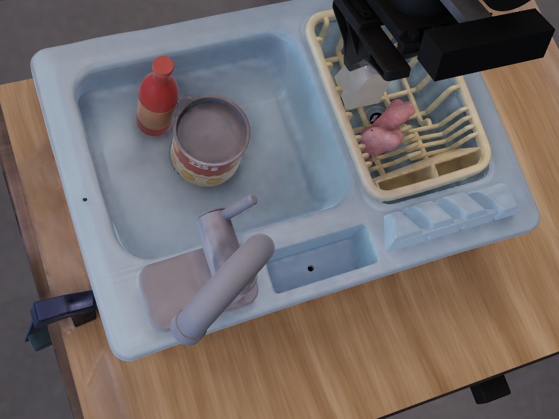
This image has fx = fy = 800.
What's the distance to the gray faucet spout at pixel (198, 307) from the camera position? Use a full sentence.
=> The gray faucet spout at pixel (198, 307) sits 470 mm from the camera.
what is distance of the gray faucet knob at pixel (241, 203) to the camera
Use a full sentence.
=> Seen from the camera, the gray faucet knob at pixel (241, 203) lies at a depth of 585 mm.
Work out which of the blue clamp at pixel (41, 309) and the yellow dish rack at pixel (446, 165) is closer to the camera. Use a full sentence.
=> Looking at the blue clamp at pixel (41, 309) and the yellow dish rack at pixel (446, 165), the camera sits closer to the blue clamp.
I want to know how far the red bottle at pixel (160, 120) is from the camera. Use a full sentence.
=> The camera's distance to the red bottle at pixel (160, 120) comes out to 685 mm.
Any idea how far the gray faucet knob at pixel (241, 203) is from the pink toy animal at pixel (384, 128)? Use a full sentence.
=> distance from the gray faucet knob at pixel (241, 203) to the pink toy animal at pixel (384, 128) is roughly 201 mm
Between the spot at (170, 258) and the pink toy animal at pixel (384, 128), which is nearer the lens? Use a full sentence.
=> Looking at the pink toy animal at pixel (384, 128) and the spot at (170, 258), what sits nearer the lens is the spot at (170, 258).
